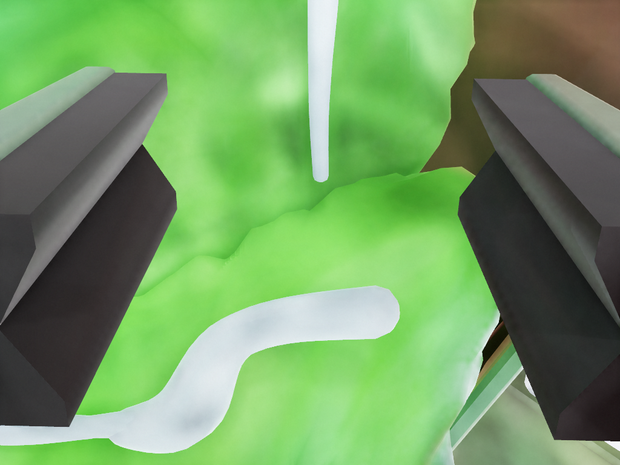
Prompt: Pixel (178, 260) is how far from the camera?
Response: About 19.9 cm from the camera.

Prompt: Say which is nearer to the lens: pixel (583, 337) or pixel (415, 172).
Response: Pretty sure it's pixel (583, 337).

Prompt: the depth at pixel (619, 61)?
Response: Roughly 31.1 cm.

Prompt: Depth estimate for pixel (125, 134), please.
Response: I'd estimate 7.6 cm.

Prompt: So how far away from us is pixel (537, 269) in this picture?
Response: 7.4 cm from the camera.

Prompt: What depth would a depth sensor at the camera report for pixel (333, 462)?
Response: It's roughly 19.9 cm from the lens.

